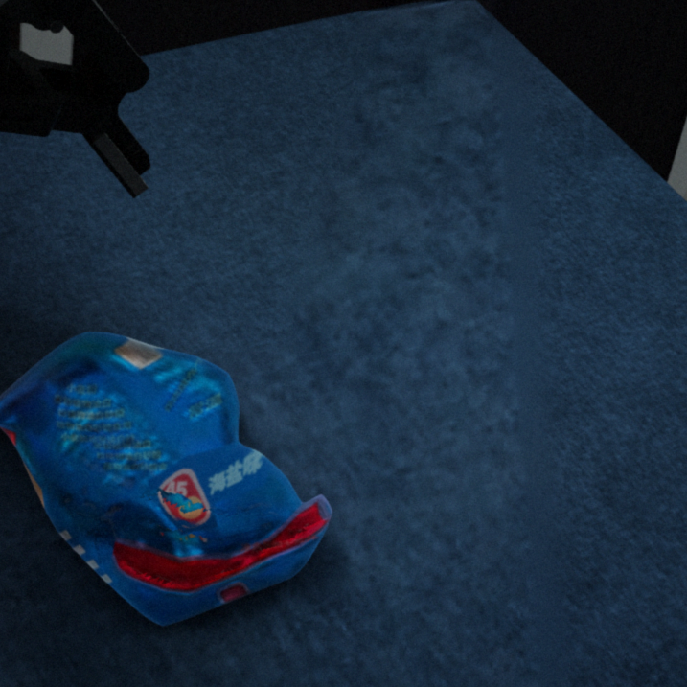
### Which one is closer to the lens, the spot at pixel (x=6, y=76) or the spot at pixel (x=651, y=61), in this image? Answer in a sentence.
It's the spot at pixel (x=6, y=76).

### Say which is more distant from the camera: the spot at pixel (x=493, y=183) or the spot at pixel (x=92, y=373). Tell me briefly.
Looks like the spot at pixel (x=493, y=183).

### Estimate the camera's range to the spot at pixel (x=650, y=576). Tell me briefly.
77 centimeters, roughly.

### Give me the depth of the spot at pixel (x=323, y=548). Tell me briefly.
Approximately 76 centimeters.

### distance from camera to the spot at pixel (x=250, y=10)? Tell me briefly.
Somewhere near 133 centimeters.

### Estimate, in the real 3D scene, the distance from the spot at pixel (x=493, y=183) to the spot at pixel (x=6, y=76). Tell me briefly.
46 centimeters

